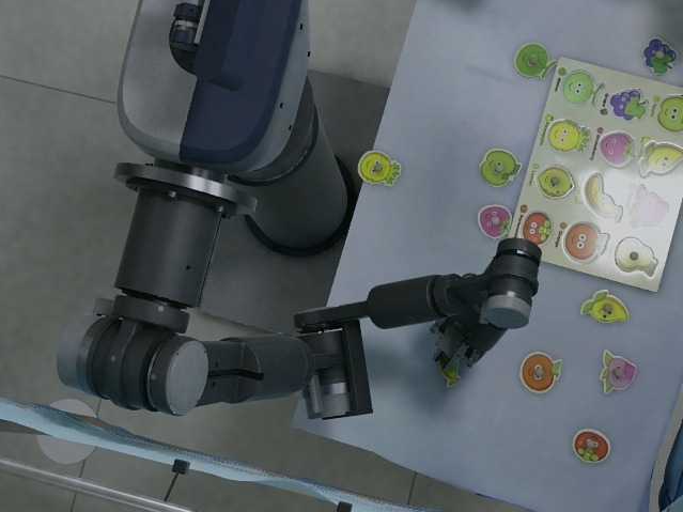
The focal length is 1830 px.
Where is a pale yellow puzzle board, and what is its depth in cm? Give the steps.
Location: (593, 105)
Opposite edges: (580, 272), (635, 76)
Size in pixels = √((635 - 580)² + (272 - 76)²) = 204 px
Physical size ≈ 29.8 cm
Depth = focal length · physical size / size in pixels = 1830 · 29.8 / 204 = 267.3 cm
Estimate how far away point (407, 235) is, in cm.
266.4
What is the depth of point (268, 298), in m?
3.377
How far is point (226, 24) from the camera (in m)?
1.955
